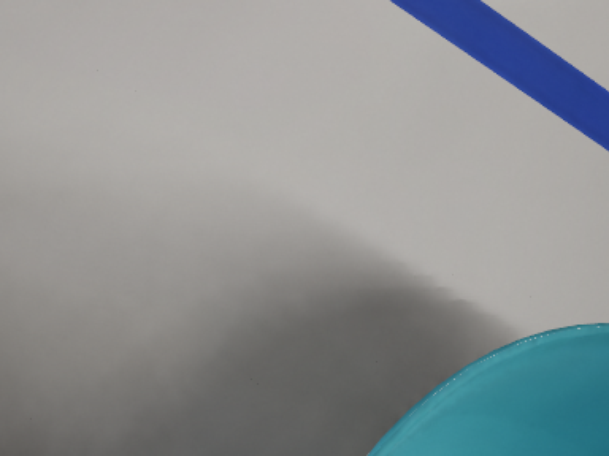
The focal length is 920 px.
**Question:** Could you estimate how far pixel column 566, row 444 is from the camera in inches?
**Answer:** 7.9

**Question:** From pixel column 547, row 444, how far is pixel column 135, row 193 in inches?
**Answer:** 4.4

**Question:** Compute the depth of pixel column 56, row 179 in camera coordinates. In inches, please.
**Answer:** 8.4

